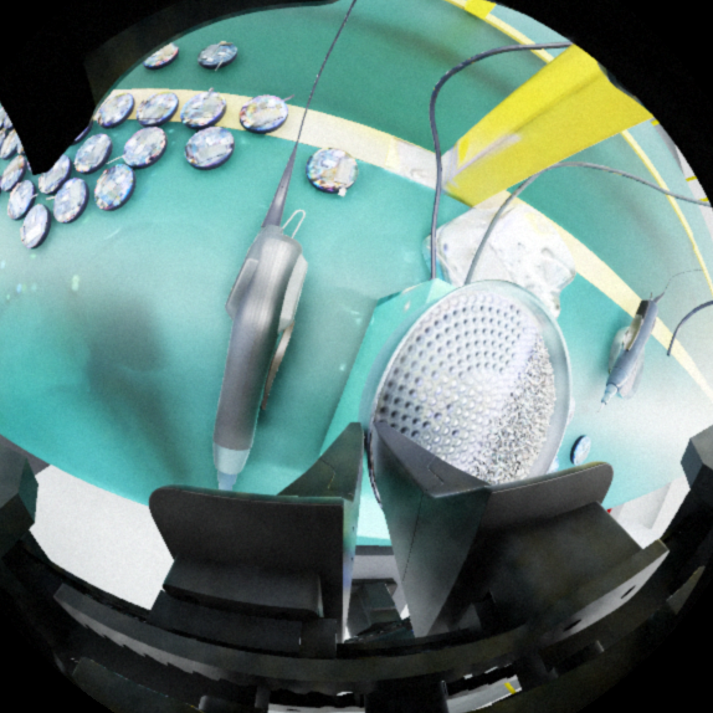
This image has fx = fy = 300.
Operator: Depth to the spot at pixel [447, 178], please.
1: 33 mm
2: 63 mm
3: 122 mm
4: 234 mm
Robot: 4
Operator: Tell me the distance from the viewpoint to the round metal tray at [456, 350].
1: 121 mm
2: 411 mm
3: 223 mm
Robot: 1
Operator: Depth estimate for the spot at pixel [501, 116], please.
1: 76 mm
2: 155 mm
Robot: 2
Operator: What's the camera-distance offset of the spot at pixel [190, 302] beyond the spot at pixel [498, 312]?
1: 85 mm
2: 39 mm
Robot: 1
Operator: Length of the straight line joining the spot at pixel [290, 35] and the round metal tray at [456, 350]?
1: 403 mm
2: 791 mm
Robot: 1
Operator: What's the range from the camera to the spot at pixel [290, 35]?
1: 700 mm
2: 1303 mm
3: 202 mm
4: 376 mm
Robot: 3
